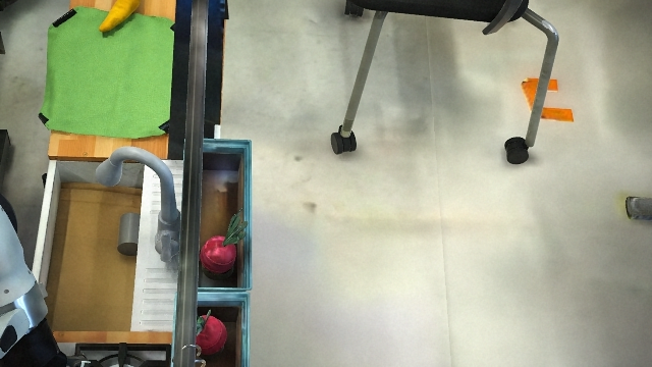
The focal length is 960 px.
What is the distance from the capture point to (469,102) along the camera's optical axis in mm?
2570

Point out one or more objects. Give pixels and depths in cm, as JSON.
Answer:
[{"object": "red radish", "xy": [216, 257], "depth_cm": 134.7}, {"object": "faucet handle", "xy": [167, 247], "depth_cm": 145.0}, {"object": "grey faucet", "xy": [108, 175], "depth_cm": 142.0}, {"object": "orange-yellow carrot", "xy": [126, 9], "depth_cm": 178.9}]

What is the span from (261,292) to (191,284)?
1.242 metres

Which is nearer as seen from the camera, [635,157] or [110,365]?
[110,365]

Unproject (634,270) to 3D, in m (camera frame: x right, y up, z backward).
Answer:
(0.739, -0.209, -2.308)

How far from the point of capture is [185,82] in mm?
1478

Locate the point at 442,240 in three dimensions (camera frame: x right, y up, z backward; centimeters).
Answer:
(27.8, -13.5, -229.8)

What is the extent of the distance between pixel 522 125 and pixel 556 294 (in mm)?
507

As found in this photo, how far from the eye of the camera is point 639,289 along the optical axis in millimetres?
2279

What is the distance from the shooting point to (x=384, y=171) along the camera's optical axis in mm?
2400

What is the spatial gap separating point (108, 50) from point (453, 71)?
1.149m

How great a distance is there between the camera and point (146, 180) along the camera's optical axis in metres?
1.604

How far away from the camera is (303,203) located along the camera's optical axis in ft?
7.595

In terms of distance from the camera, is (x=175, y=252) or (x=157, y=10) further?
(x=157, y=10)

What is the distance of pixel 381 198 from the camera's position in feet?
7.711

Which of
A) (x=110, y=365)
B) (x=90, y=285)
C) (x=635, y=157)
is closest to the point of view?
(x=110, y=365)

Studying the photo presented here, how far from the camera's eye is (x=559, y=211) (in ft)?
7.835

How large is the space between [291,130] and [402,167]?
0.296 m
